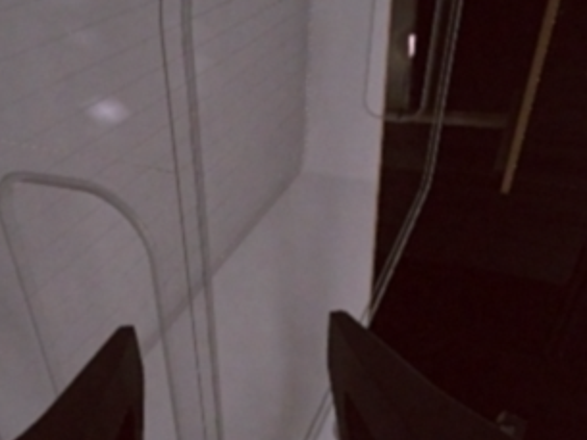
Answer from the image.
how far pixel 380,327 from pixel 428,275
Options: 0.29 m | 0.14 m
0.29 m
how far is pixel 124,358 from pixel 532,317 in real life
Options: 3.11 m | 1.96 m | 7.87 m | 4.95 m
1.96 m
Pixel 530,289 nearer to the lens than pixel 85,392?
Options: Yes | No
No
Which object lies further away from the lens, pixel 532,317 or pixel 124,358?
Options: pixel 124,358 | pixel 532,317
pixel 532,317
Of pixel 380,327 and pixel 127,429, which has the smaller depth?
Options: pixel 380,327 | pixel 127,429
pixel 127,429
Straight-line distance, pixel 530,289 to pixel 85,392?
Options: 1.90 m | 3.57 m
1.90 m
